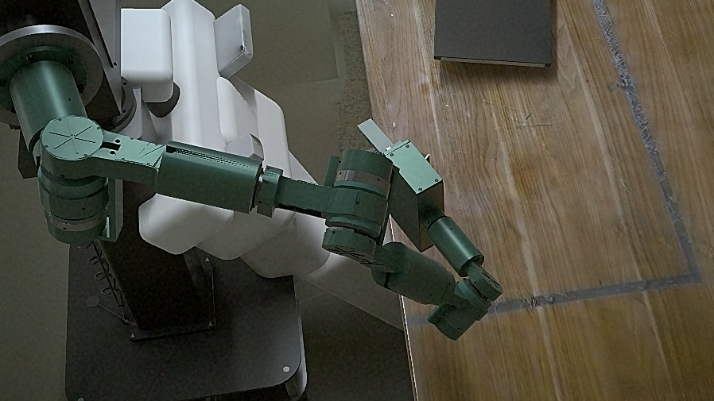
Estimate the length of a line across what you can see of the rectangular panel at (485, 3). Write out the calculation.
Actual size ≈ 21.8 cm
Edges: (435, 2), (550, 6)
Size in the image = √((550 - 435)² + (6 - 2)²) = 115 px
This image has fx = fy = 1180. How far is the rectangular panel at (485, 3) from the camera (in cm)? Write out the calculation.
Distance = focal length · actual size / size in the image = 1180 · 21.8 / 115 = 223.7 cm
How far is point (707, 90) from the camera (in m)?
2.170
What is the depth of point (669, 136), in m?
2.106
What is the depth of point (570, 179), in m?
2.056
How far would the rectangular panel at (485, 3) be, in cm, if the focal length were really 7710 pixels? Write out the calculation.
Distance = focal length · actual size / size in the image = 7710 · 21.8 / 115 = 1461.5 cm
